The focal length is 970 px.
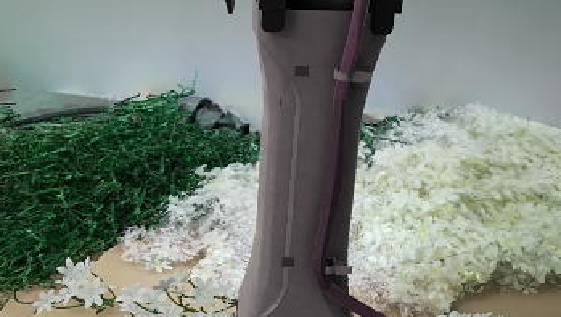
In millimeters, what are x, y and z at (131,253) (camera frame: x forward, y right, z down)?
(1029, -159, 101)

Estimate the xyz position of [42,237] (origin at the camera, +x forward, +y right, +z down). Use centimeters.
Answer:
(103.8, -25.8, 8.5)

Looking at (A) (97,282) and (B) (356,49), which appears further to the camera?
(A) (97,282)

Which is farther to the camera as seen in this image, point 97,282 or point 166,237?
point 166,237

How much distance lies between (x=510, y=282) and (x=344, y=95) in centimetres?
62.4

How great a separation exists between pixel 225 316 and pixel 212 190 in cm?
25.3

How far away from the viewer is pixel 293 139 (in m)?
0.48

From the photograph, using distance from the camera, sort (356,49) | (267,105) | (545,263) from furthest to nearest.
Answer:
1. (545,263)
2. (267,105)
3. (356,49)

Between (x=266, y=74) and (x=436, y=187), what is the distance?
0.63 metres

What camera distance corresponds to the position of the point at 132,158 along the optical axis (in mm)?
1129

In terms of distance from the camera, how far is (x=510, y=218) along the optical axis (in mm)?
1062

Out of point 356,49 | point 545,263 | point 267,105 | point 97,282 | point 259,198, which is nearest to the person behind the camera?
point 356,49

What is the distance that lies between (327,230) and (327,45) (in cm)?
9.3

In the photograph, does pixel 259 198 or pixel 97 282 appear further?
pixel 97 282

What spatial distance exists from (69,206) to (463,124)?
47.8 cm

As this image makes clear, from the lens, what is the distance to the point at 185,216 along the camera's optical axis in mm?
1104

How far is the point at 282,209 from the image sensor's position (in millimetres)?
496

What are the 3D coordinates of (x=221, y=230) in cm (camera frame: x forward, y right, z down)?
(108.1, -6.6, 8.1)

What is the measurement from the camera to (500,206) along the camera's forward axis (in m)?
1.08

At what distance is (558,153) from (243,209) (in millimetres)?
383

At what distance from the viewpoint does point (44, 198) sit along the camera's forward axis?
3.720 feet

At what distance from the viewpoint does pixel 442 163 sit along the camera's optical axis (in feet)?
3.58

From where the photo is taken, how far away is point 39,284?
3.397ft
